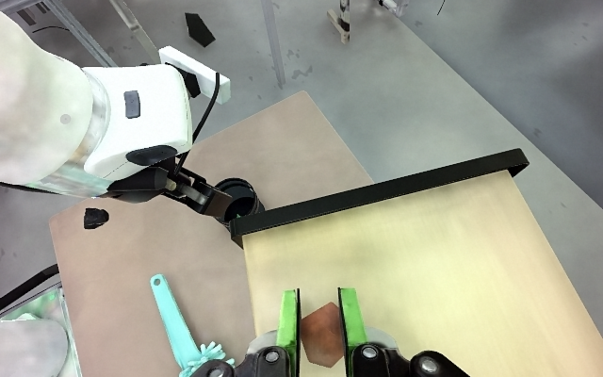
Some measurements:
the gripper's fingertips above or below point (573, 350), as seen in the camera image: above
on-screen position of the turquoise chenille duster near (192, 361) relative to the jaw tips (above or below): below
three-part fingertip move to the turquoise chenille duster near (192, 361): 7.0in to the left; 10.5in down; 8.7in forward
